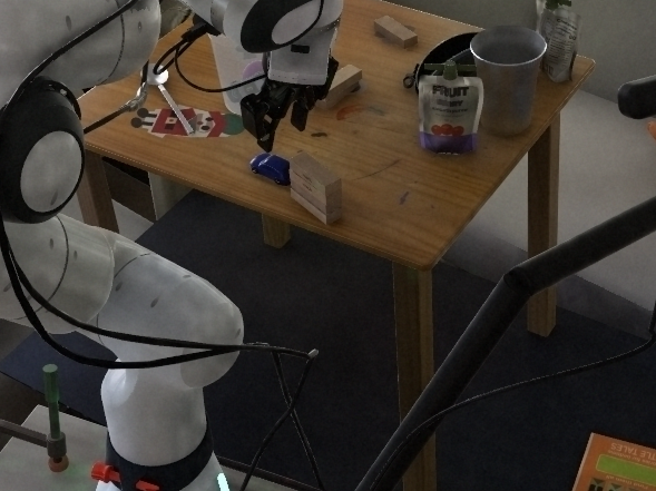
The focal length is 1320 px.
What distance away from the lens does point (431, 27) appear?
196.8 cm

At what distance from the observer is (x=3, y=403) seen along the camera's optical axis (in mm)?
2283

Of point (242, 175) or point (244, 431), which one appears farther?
point (244, 431)

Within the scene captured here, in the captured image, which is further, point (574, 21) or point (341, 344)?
point (341, 344)

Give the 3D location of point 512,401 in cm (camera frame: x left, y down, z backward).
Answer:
(-29.1, 24.6, -211.8)

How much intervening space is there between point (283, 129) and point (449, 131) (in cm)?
23.4

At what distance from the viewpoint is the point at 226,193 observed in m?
1.69

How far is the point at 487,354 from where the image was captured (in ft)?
3.52

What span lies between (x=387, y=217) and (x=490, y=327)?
59.0cm

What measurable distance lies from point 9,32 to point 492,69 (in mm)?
772

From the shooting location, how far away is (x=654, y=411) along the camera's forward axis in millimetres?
2093

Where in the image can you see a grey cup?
[521, 52]

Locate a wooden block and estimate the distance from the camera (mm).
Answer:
[315, 173], 1613 mm

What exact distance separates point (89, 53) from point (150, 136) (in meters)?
0.69

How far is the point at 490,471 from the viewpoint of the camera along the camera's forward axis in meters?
2.01

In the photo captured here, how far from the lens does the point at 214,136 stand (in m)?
1.79

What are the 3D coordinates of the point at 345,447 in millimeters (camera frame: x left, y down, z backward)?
(-27, 311, -2058)

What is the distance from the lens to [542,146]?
192.7 cm

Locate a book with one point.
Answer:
(620, 490)

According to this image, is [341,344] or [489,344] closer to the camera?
[489,344]
